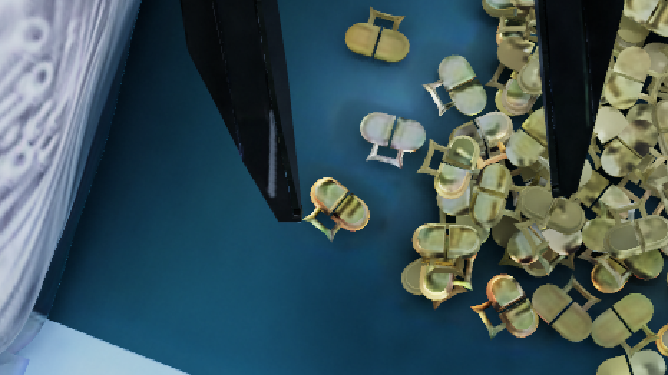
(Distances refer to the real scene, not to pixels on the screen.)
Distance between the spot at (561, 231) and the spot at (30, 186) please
6 in
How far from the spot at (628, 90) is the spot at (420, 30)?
3 in
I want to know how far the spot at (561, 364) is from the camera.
20 in
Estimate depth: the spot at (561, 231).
20 in
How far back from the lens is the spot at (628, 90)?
20 in
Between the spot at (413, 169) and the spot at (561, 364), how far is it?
3 in
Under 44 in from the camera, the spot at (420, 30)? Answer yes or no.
Yes
